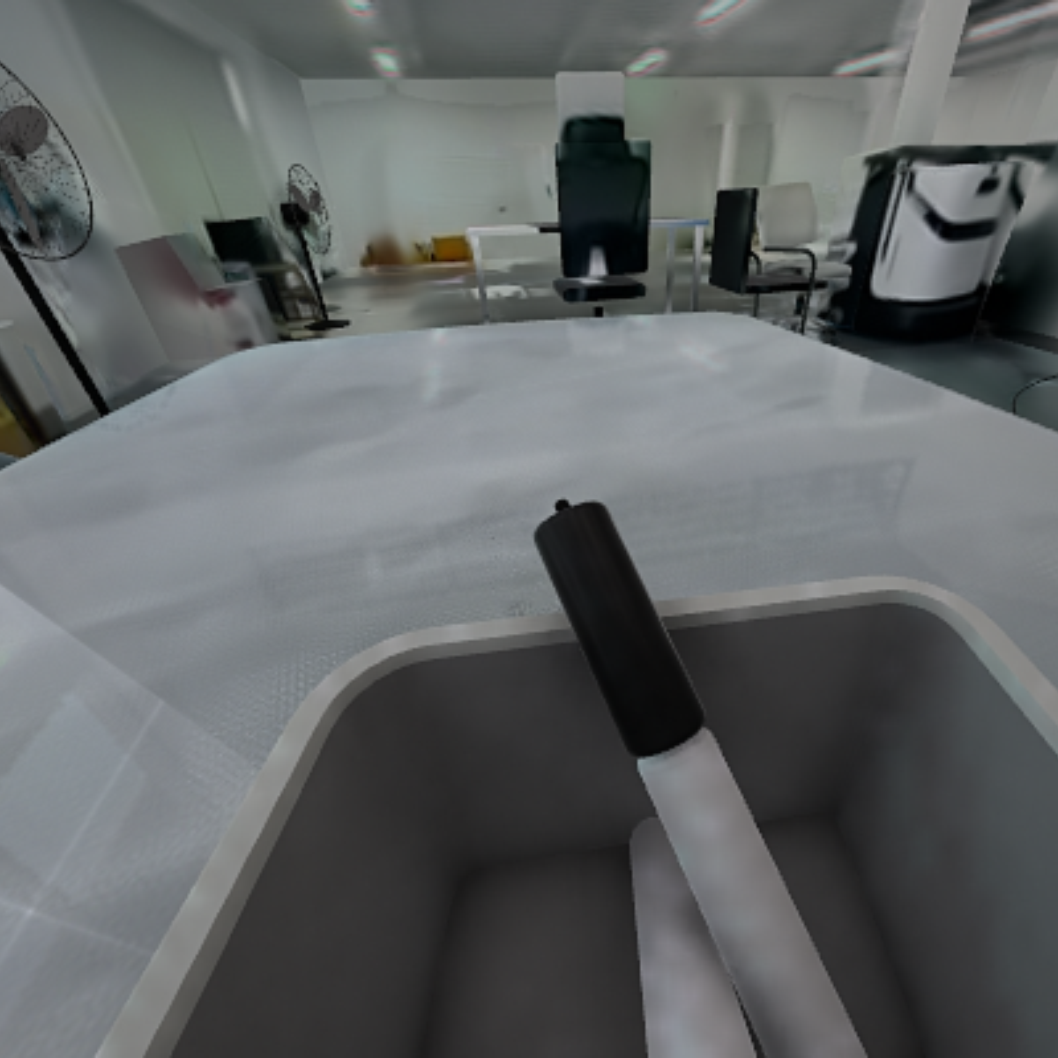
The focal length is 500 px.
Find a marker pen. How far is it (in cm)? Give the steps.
Position in the image: (781, 1003)
Edge pixels: (706, 925), (785, 887)
Size in pixels = √((785 - 706)² + (925 - 887)²) = 88 px
Real size ≈ 1.3 cm
Distance = focal length · real size / size in pixels = 500 · 1.3 / 88 = 7.4 cm
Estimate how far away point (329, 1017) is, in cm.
7.1
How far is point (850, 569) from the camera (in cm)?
21.6
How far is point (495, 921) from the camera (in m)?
0.112
